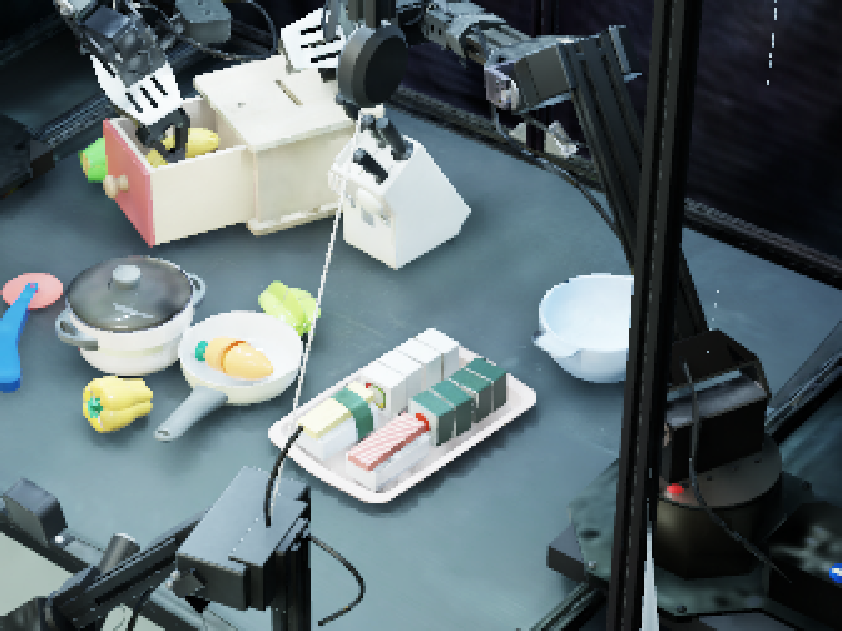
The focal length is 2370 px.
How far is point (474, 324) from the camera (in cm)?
227.5
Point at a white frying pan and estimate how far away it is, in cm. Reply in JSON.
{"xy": [269, 339], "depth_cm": 225.2}
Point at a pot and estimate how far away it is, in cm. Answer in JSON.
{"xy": [126, 356], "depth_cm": 221.4}
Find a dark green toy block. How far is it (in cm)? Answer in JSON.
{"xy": [437, 411], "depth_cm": 210.8}
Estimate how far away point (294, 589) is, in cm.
147.0
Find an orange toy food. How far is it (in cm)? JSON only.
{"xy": [214, 359], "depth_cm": 220.8}
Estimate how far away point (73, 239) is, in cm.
242.2
